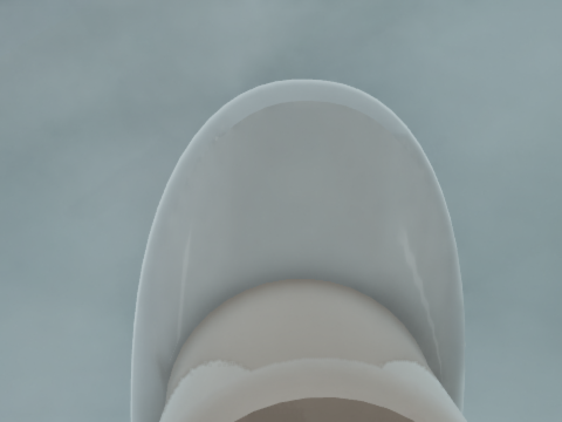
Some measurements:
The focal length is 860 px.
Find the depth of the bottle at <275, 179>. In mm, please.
95
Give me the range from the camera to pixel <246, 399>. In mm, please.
63
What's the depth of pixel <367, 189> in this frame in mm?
95
